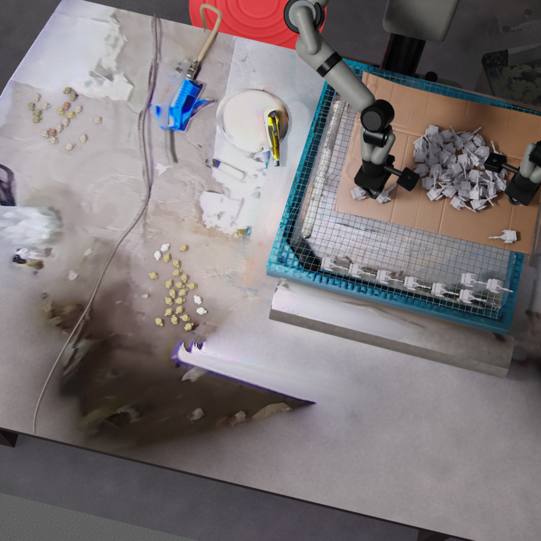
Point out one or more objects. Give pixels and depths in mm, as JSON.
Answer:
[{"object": "white round disc", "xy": [237, 125], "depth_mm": 2961}, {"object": "big grey cylinder", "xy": [338, 320], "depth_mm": 2709}, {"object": "blue air blow gun", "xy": [187, 103], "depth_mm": 2968}]

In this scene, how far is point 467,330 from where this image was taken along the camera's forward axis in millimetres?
2718

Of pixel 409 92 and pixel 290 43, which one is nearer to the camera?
pixel 409 92

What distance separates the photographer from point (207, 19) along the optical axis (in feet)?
11.172

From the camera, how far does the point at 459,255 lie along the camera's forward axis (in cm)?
287.8

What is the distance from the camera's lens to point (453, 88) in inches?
117.34

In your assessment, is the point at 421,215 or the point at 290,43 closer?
the point at 421,215

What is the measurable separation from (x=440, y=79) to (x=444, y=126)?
782 mm

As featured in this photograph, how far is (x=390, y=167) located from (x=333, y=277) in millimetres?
309

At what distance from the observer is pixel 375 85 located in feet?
9.695

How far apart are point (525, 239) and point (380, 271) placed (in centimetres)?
38.0

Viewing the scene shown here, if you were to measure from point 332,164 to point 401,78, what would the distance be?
29.6 centimetres

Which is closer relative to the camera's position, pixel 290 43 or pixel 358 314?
pixel 358 314

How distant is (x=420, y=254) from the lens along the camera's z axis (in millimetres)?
2874

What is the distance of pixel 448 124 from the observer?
9.635 feet

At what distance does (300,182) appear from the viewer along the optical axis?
2873mm

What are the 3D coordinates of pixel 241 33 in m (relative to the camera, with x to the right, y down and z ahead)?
(-0.088, -0.710, 3.397)

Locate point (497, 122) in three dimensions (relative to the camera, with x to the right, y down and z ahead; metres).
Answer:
(0.588, -0.384, 2.942)
